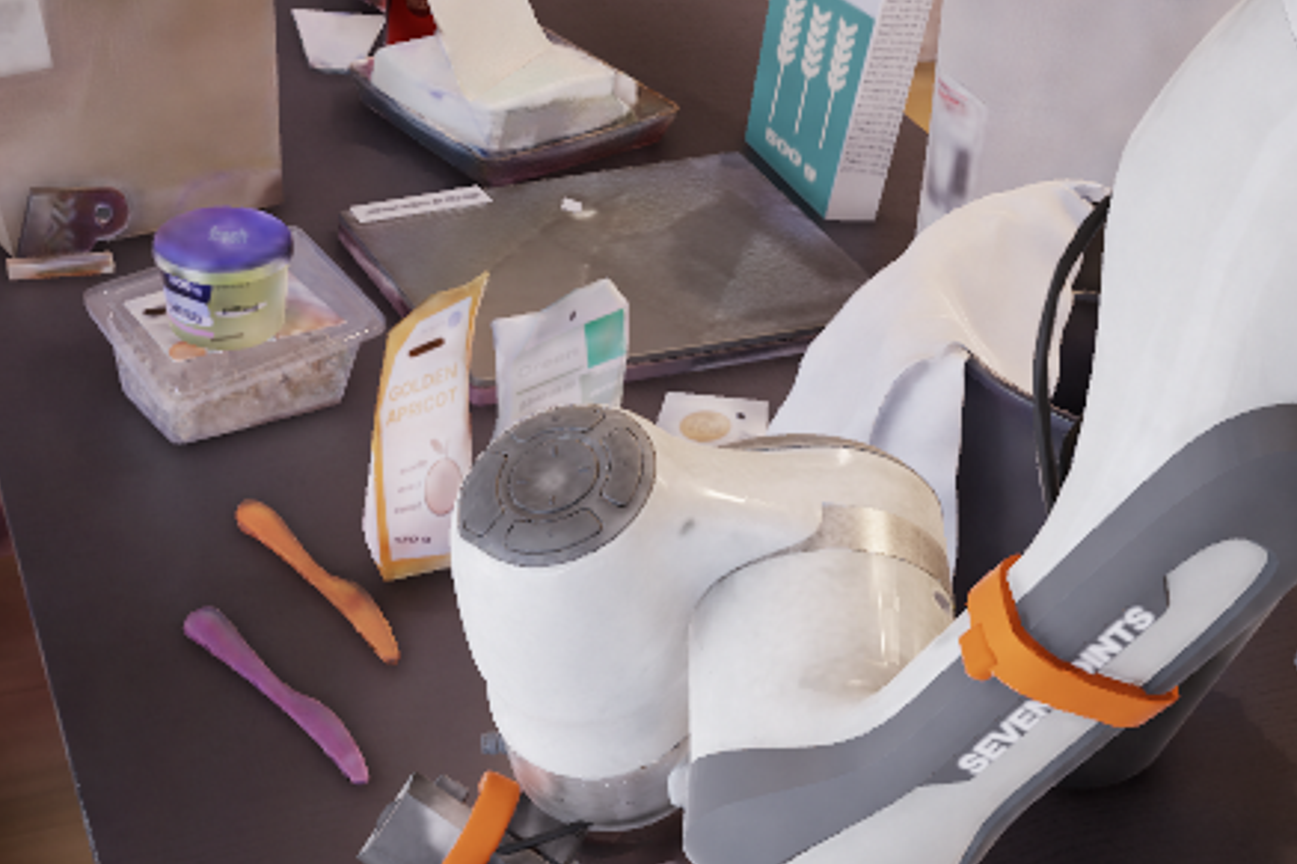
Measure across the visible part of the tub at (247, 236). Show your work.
Physical size ≈ 9.2 cm
Opposite edges: (151, 244), (293, 244)
Apparent size = 293 − 151 = 142 px
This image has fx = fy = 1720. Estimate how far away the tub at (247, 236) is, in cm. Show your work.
Depth = focal length × physical size / apparent size = 1720 × 9.2 / 142 = 111.4 cm
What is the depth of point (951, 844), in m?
0.546
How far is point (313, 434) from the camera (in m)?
1.210
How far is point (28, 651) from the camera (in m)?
2.109
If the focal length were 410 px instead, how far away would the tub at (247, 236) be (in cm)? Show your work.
Depth = focal length × physical size / apparent size = 410 × 9.2 / 142 = 26.6 cm
